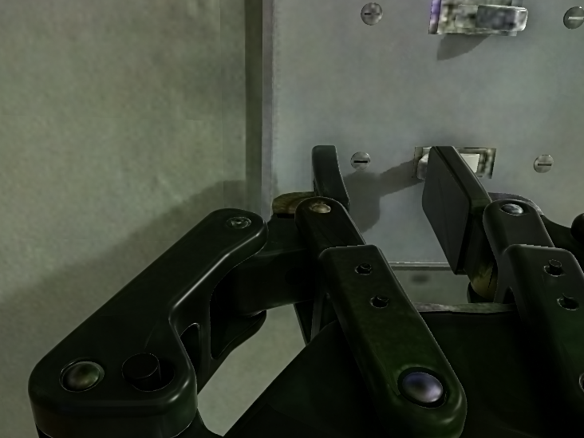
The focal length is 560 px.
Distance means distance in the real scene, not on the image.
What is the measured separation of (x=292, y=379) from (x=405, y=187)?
4.46 inches

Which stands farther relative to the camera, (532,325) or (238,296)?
(238,296)

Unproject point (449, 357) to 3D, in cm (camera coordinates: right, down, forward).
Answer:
(2.5, 2.2, 9.1)

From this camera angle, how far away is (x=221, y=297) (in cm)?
12.5

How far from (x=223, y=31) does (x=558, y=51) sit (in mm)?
102

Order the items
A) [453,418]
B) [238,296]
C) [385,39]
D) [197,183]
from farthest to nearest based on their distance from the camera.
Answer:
[197,183]
[385,39]
[238,296]
[453,418]

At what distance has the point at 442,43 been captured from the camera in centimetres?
16.7

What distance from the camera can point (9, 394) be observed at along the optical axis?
22.6 cm

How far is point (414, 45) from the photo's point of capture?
167mm

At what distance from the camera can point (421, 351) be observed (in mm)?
81

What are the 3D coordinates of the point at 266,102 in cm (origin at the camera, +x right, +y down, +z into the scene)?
(-0.8, -3.6, 17.4)

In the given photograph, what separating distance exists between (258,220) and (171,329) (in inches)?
1.44

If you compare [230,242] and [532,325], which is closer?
[532,325]

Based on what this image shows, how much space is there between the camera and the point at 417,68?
17.1 cm

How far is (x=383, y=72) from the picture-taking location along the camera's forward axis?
171 millimetres

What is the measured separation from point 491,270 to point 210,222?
6.6cm

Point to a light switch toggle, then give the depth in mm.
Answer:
(494, 21), 158 mm

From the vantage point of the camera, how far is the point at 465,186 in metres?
0.142
